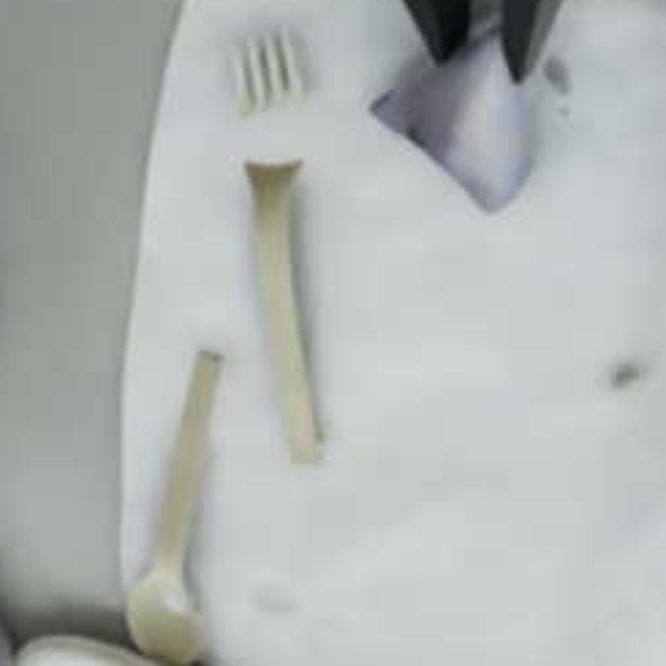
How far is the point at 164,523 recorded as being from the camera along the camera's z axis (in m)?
0.20

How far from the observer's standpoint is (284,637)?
197 mm

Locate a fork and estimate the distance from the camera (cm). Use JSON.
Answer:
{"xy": [273, 284], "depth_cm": 17.1}

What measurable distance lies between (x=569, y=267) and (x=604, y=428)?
53mm

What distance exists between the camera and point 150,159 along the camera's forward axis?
0.19 metres

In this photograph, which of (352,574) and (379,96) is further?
(352,574)

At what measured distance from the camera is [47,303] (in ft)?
0.71

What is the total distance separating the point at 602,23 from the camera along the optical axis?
0.14 meters

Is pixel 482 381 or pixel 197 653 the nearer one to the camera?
pixel 482 381

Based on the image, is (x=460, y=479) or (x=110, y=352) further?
(x=110, y=352)

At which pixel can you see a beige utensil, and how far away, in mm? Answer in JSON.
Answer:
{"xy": [159, 629], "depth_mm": 212}

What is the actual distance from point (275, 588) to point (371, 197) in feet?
0.49

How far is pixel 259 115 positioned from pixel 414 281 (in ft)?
0.25

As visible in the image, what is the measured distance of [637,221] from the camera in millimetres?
145

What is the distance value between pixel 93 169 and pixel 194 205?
0.06 m

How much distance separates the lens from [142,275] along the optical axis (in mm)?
198

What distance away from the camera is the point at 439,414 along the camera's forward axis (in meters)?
0.17

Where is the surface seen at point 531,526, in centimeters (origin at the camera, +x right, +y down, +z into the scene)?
(6.2, 6.7, 16.5)

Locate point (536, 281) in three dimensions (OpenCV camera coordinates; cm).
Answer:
(6.2, -1.4, 15.7)
